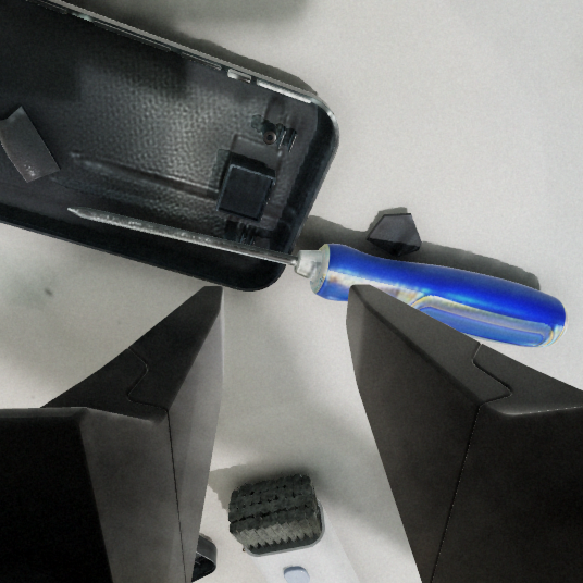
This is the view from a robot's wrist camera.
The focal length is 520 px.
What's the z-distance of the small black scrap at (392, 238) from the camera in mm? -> 182 mm
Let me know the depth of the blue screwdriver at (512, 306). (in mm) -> 180 mm
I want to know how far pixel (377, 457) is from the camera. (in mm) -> 252 mm
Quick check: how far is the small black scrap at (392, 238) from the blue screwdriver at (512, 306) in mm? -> 46 mm
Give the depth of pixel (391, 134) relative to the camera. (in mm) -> 164 mm
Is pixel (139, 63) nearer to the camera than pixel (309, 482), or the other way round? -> Pixel (139, 63)
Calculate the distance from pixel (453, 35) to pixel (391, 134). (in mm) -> 30 mm
